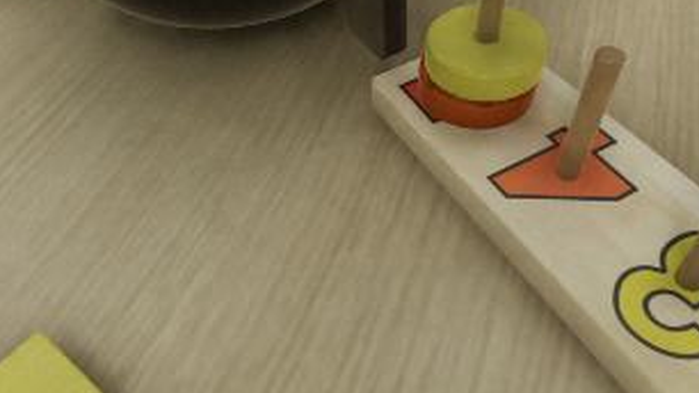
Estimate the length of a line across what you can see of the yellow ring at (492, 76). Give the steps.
Actual span: about 3.5 cm
Opposite edges: (425, 52), (548, 52)
Apparent span = 548 - 425 = 123 px
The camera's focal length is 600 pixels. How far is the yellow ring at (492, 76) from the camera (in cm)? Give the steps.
Distance = focal length * actual span / apparent span = 600 * 3.5 / 123 = 17.1 cm
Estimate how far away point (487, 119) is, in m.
0.18
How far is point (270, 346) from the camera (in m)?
0.16
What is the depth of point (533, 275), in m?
0.16
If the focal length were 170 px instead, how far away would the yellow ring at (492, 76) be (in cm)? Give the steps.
Distance = focal length * actual span / apparent span = 170 * 3.5 / 123 = 4.8 cm
